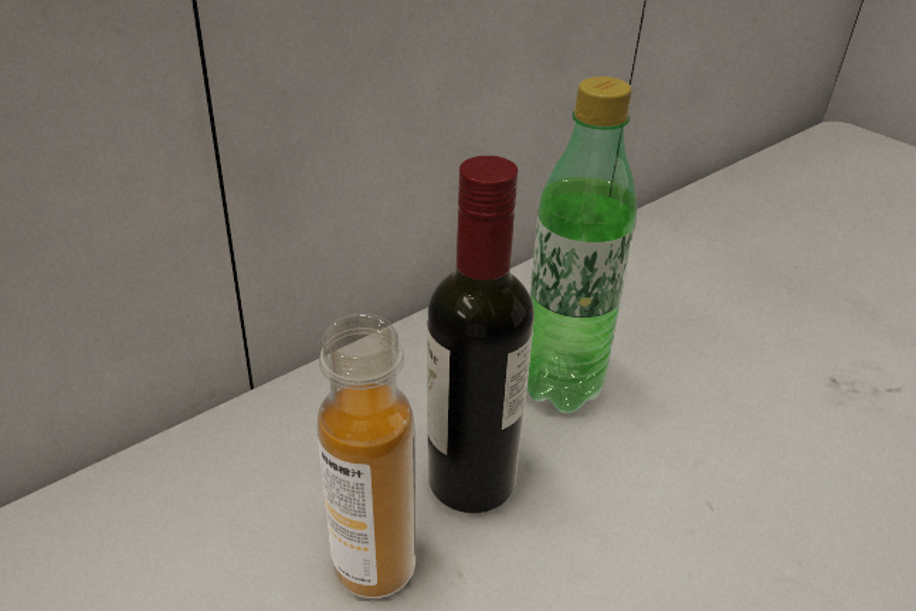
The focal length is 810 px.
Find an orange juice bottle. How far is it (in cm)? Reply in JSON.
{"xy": [366, 471], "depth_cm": 40.7}
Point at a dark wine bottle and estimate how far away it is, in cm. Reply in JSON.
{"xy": [487, 352], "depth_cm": 44.0}
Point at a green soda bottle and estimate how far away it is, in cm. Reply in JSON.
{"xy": [587, 291], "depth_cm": 51.9}
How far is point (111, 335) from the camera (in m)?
0.527
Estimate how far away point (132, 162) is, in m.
0.475
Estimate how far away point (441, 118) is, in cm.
60.7
